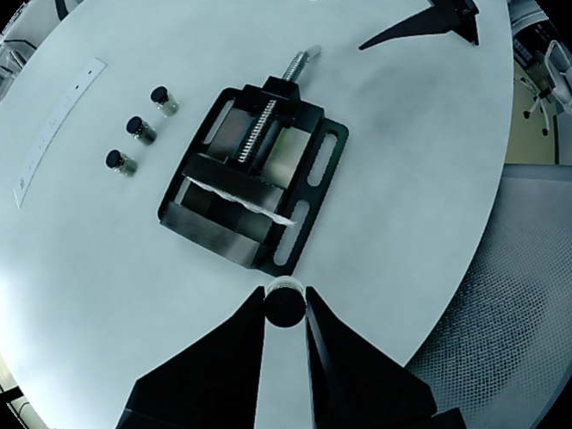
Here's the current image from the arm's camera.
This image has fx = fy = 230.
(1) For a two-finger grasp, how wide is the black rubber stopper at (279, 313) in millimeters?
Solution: 18 millimeters
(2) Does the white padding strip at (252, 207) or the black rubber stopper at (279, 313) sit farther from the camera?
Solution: the white padding strip
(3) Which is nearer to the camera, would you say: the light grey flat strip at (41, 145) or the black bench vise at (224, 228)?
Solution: the black bench vise
